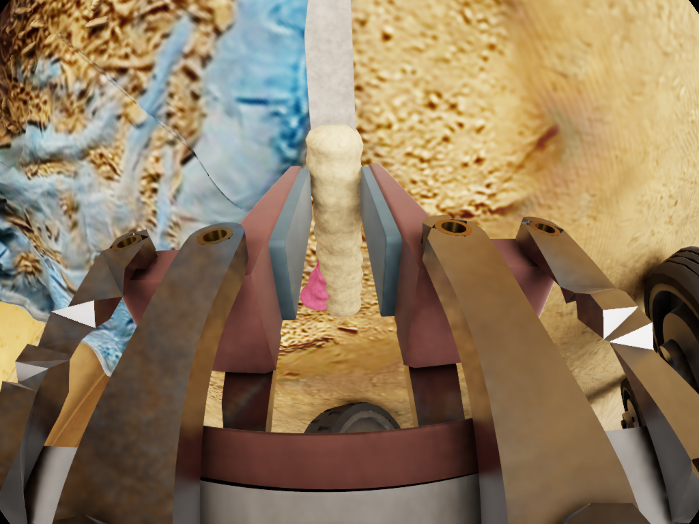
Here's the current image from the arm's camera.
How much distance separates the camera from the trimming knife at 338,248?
0.120 metres from the camera.
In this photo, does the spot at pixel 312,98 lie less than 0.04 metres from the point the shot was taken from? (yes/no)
No
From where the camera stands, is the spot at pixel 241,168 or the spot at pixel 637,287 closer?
Pretty sure it's the spot at pixel 241,168.
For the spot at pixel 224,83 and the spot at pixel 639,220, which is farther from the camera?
The spot at pixel 639,220, it's more distant.
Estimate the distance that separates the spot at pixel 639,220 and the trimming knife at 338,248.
Estimated: 0.217 metres.
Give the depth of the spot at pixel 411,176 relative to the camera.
0.148 metres.
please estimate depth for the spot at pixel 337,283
Its depth is about 0.135 metres.
